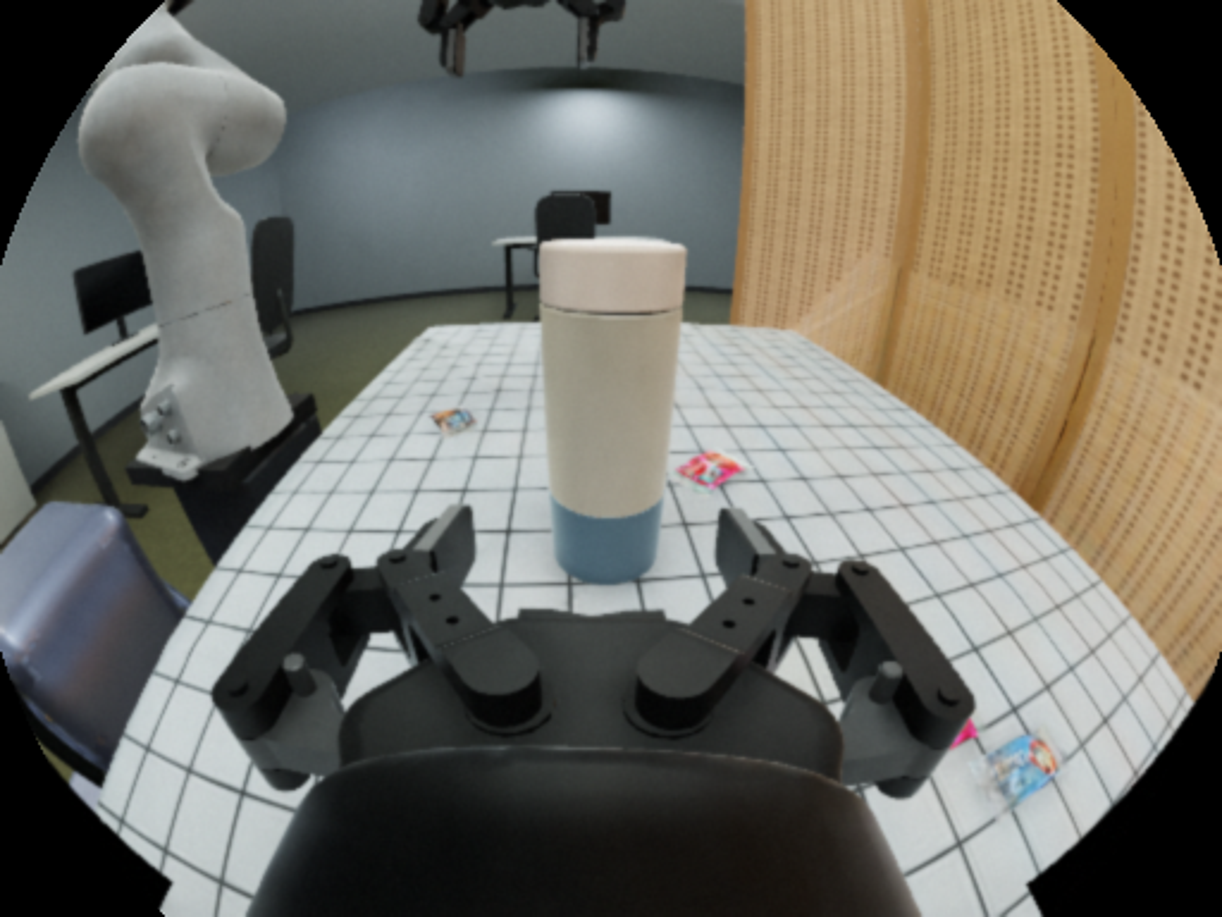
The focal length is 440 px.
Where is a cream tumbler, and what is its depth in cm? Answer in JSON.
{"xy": [605, 419], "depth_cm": 18.4}
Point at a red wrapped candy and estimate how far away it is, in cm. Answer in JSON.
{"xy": [693, 474], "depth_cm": 32.8}
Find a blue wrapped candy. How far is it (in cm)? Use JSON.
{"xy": [989, 770], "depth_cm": 11.4}
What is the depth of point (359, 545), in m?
0.254
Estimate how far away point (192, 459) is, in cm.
28.8
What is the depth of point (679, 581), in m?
0.242
